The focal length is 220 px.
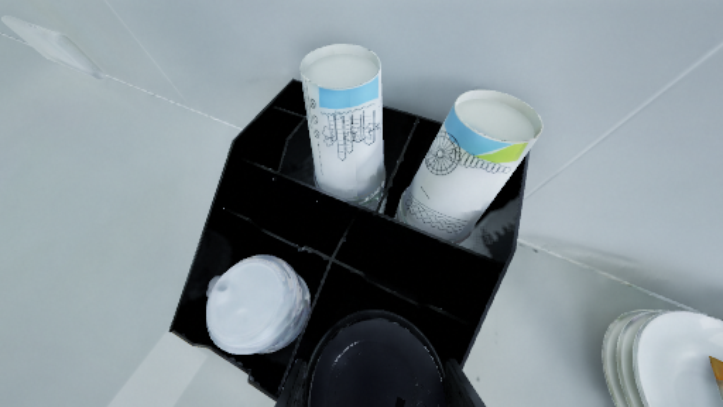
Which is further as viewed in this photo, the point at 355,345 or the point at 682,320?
the point at 682,320

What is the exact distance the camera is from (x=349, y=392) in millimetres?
127

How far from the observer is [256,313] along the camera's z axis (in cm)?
20.4

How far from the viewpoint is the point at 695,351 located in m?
0.22

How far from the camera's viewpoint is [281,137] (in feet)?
0.87

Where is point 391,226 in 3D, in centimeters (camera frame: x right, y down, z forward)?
(2.7, 2.1, 19.6)

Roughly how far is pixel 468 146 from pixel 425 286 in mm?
204

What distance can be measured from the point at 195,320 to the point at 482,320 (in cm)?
29.0

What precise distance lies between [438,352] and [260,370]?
7.24 inches

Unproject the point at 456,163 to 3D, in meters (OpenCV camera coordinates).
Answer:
(0.067, -0.028, 0.155)

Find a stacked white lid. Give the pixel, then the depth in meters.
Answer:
[239,294], 0.211 meters

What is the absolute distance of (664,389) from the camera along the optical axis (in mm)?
208

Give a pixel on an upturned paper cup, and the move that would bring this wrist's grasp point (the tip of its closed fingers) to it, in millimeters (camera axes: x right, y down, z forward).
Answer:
[346,173], offset (-23, -134, 71)

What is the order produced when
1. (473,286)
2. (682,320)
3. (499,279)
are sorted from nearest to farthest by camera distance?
1. (499,279)
2. (473,286)
3. (682,320)

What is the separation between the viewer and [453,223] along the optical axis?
19.8 cm

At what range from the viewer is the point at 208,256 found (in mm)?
228

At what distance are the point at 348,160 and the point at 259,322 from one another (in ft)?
0.55

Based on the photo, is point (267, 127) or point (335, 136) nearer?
point (335, 136)

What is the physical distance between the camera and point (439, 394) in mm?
125
